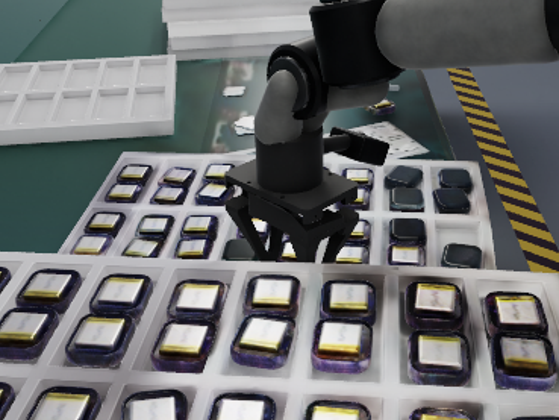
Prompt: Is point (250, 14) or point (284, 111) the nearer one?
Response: Point (284, 111), I think.

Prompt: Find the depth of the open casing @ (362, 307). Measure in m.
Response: The depth is 0.564m.

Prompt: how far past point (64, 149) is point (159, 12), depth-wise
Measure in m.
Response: My estimate is 0.572m.

